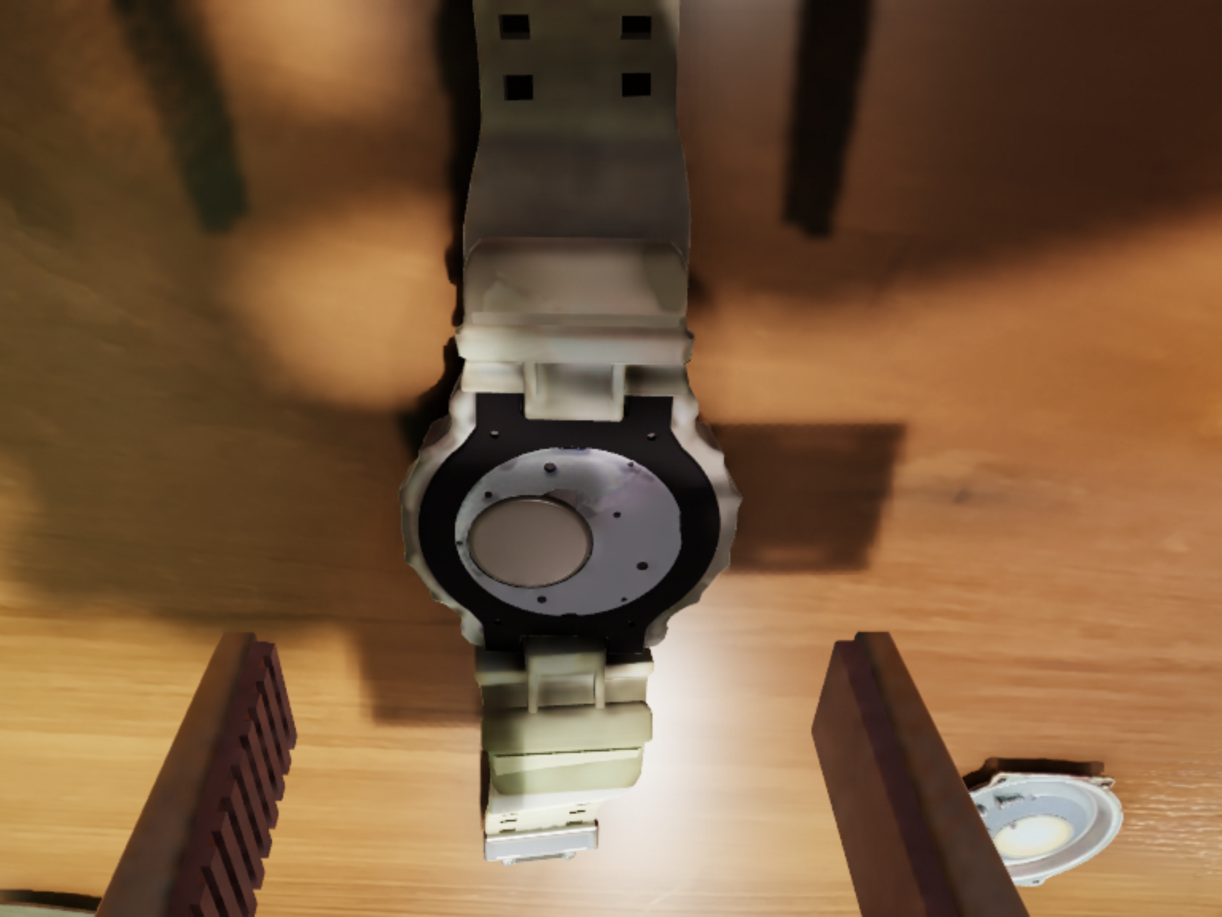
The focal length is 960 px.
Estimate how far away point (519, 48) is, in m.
0.119
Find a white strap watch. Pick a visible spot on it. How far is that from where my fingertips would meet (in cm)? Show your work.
Where the fingertips would meet: pixel (553, 633), depth ≈ 13.8 cm
White strap watch: pixel (548, 416), depth ≈ 13.2 cm
Forward = object depth - fingertip depth = 13.2 - 13.8 = -0.6 cm
Right of the fingertips ≈ -0.1 cm
Down from the fingertips ≈ -3.1 cm
Total distance = sqrt(forward^2 + right^2 + down^2) = sqrt((-0.6)^2 + (-0.1)^2 + (-3.1)^2) = 3.2 cm
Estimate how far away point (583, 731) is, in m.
0.166
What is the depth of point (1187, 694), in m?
0.197
